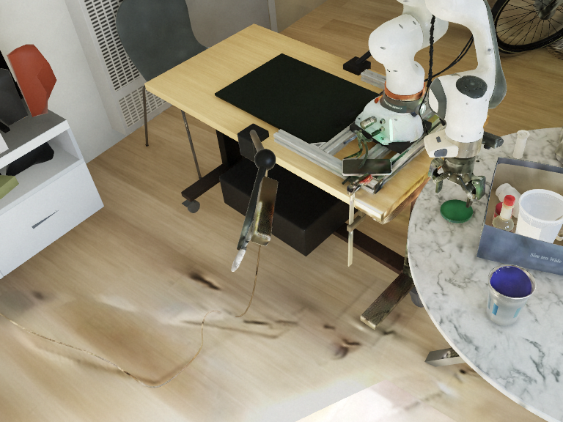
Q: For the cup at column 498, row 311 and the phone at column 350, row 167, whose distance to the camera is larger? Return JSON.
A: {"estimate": "phone"}
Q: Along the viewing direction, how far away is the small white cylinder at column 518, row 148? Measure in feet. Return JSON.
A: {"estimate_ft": 5.4}
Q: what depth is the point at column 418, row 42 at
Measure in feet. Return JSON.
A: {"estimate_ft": 5.0}
